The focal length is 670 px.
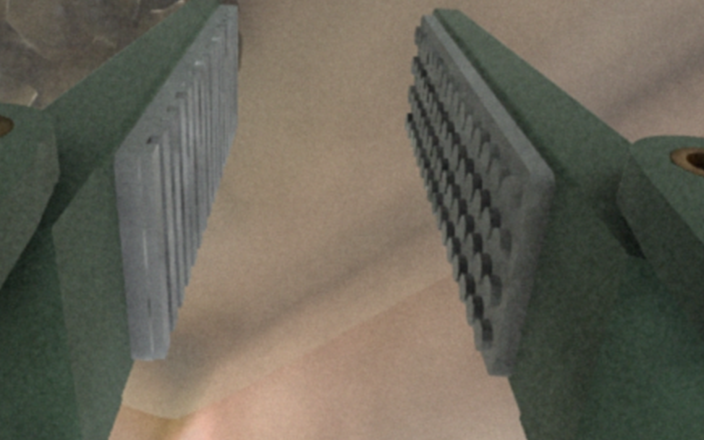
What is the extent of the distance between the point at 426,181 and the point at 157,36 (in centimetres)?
4.3

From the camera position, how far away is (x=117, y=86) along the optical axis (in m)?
0.07

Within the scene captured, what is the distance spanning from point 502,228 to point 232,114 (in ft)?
0.21

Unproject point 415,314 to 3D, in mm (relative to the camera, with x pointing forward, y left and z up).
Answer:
(195, -18, -27)

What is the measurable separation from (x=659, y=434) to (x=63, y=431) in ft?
0.14

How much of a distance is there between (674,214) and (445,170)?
4.8 cm

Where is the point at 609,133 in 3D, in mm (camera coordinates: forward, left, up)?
(64, -24, 8)

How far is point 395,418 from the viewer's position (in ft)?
0.58

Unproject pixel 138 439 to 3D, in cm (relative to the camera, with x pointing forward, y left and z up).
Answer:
(26.7, 8.5, -8.7)

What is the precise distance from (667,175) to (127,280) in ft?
0.14

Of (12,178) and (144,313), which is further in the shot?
(144,313)

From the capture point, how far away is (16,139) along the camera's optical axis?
0.04 m

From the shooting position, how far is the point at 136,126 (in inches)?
2.36

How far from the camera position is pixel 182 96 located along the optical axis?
0.07 m

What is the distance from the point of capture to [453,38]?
0.323 ft

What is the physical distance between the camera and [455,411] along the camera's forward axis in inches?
6.37

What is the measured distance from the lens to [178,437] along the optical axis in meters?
0.27

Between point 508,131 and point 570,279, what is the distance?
18 millimetres

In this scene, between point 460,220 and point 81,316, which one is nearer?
point 81,316

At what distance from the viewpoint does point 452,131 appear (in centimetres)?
8.6

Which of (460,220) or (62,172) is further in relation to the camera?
(460,220)
